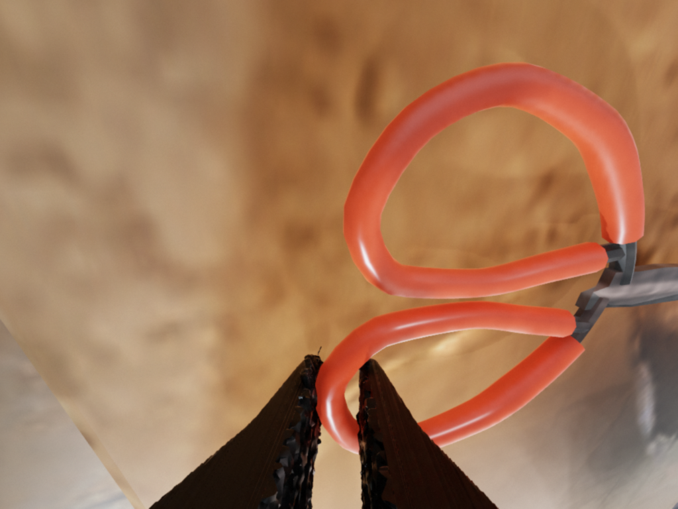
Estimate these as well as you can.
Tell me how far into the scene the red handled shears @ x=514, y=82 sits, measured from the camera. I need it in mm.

approximately 64 mm

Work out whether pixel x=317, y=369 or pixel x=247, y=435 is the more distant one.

pixel x=317, y=369

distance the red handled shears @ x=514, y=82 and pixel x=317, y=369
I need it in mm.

approximately 75 mm

